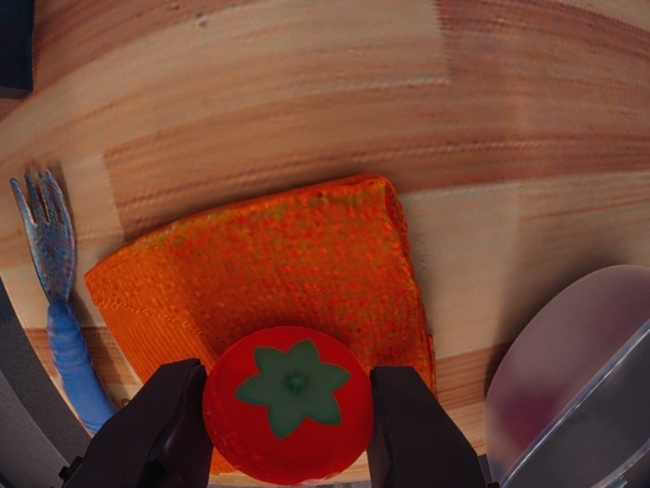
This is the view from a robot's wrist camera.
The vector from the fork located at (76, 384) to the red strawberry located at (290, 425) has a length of 4 inches.
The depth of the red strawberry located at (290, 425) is 2 inches.
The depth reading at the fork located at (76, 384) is 3 inches.
